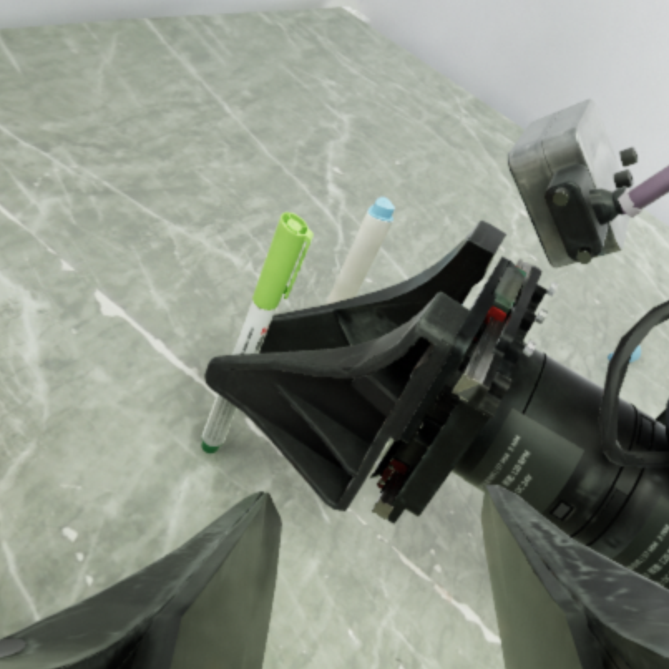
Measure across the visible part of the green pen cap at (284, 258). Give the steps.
Physical span ≈ 4.1 cm
Opposite edges: (265, 310), (300, 217)
Span in pixels = √((300 − 265)² + (310 − 217)²) = 99 px
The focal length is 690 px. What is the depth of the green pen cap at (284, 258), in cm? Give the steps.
Depth = focal length × physical span / span in pixels = 690 × 4.1 / 99 = 28.6 cm
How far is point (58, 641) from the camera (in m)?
0.072
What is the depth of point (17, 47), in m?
0.532
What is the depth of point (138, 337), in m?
0.372
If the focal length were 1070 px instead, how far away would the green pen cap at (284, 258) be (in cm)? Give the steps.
Depth = focal length × physical span / span in pixels = 1070 × 4.1 / 99 = 44.3 cm
